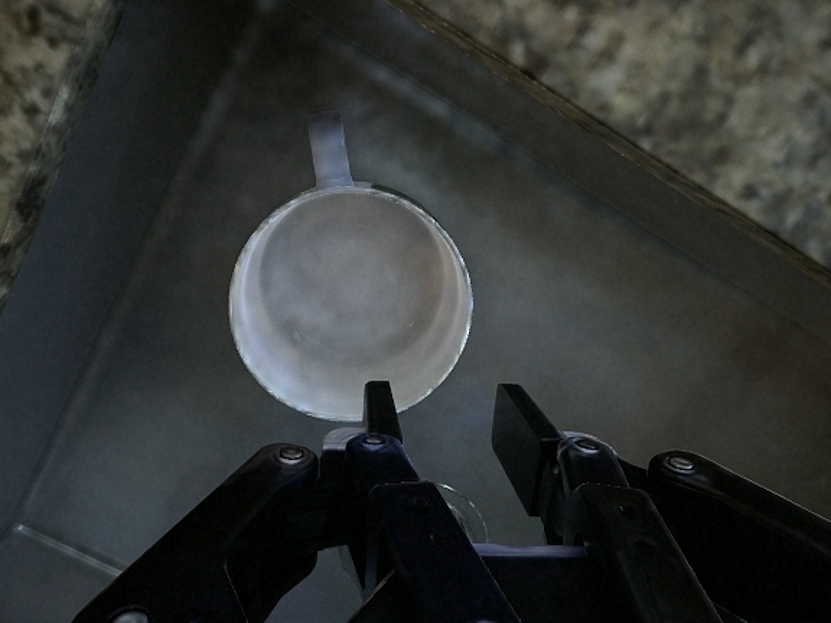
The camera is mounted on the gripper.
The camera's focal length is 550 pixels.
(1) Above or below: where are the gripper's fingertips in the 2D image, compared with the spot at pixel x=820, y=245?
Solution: below
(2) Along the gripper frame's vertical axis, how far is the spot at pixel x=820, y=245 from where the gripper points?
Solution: up: 48 mm
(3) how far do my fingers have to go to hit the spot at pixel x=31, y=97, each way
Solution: left: 123 mm; up: 92 mm; forward: 21 mm
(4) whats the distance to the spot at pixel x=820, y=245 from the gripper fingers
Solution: 129 mm
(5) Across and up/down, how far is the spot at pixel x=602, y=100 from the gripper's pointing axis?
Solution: right: 46 mm; up: 91 mm
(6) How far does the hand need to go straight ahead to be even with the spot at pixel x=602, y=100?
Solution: 16 mm
